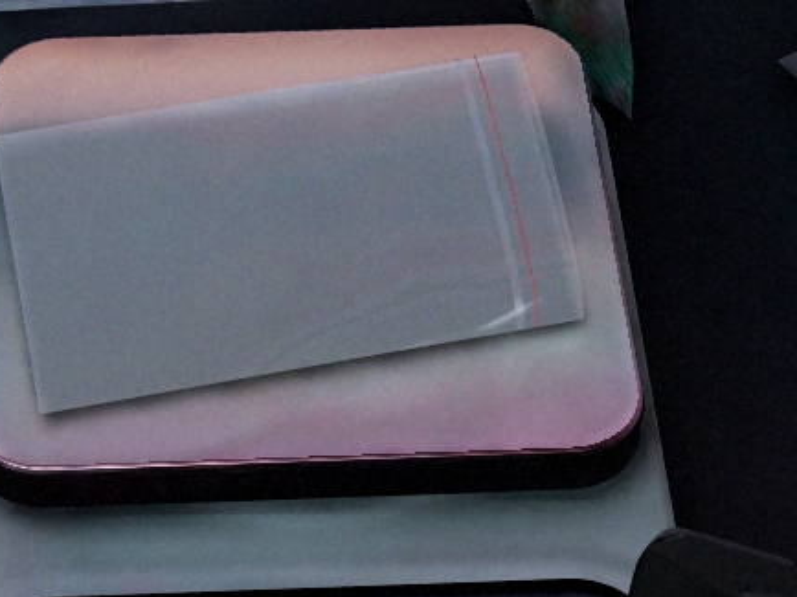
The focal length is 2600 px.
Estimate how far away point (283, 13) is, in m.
0.616
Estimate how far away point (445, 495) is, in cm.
49.3
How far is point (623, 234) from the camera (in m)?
0.544
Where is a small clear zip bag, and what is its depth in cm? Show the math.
Position in the image: (122, 217)
Edges: (15, 275), (557, 182)
Size in pixels = sqrt((557 - 15)**2 + (275 - 182)**2) = 550 px
True size ~ 10.9 cm
Distance from the camera = focal length * true size / size in pixels = 2600 * 10.9 / 550 = 51.5 cm
